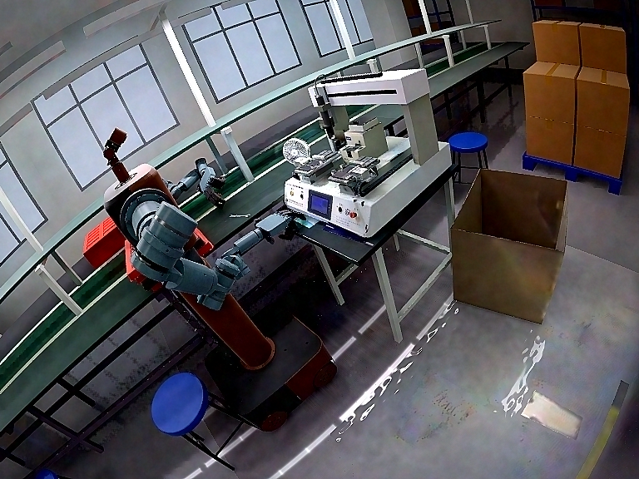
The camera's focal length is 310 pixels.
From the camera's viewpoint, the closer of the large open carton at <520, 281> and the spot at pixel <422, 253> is the large open carton at <520, 281>.
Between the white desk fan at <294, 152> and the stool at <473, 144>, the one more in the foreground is the white desk fan.
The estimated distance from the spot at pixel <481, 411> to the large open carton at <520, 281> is 0.60 m.
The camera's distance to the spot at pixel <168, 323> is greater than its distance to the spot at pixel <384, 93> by 1.19 m.
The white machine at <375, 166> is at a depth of 1.09 m.
